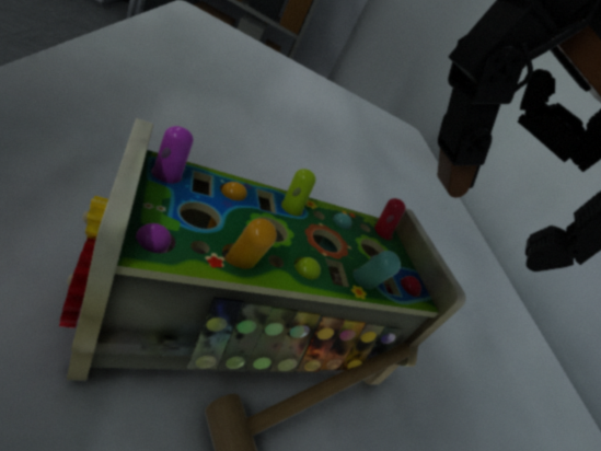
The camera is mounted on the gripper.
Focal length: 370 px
* **closest between the surface at (540, 338) and the light brown wooden mallet at (234, 426):** the light brown wooden mallet at (234, 426)
* **the surface at (151, 365) or the colourful wooden peg toy at (161, 252) farther away:** the surface at (151, 365)
* **the surface at (451, 383) observed depth:** 15.4 in
